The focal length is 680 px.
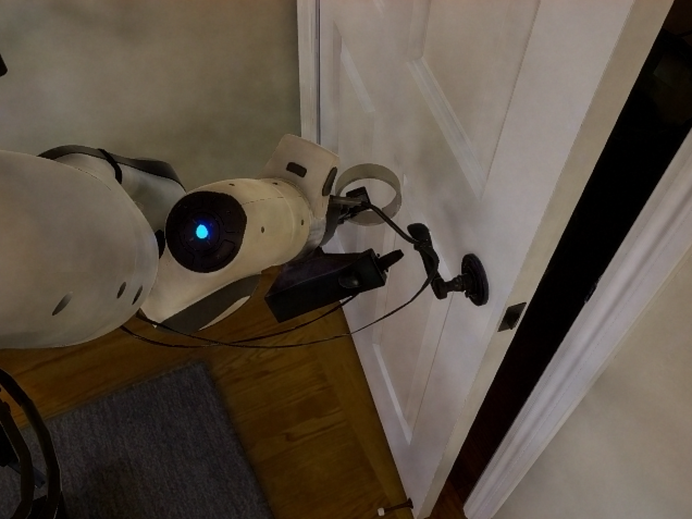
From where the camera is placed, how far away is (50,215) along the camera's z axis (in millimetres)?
328

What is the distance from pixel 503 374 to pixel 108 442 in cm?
99.4

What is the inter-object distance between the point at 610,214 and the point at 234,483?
118.3 centimetres

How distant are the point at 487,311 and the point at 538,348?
1.061 metres

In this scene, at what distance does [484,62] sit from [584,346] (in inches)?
15.47

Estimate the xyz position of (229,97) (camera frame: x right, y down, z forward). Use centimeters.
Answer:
(-26.1, -36.2, 152.2)

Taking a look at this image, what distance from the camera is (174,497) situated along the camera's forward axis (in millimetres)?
1557

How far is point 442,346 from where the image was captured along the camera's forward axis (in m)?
1.036

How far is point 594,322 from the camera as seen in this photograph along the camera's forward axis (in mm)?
829

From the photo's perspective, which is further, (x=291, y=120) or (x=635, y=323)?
(x=291, y=120)

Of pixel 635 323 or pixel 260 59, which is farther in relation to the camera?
pixel 260 59

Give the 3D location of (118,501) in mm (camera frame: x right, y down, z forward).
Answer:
(-517, 548, 1549)

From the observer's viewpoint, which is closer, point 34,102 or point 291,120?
point 34,102

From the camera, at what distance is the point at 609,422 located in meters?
0.889

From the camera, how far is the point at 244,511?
1.544 meters

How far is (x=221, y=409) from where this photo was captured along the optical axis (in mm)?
1683

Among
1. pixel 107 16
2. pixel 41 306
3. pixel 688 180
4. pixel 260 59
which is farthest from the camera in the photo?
pixel 260 59

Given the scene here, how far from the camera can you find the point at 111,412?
65.73 inches

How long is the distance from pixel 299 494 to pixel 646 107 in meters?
1.428

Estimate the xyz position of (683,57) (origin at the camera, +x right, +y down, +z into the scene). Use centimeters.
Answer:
(88.0, -52.7, 177.5)

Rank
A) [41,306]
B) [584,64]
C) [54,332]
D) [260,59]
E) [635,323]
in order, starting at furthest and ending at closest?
[260,59] > [635,323] > [584,64] > [54,332] > [41,306]

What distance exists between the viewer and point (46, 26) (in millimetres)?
1214

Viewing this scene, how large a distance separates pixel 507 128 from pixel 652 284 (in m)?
0.221
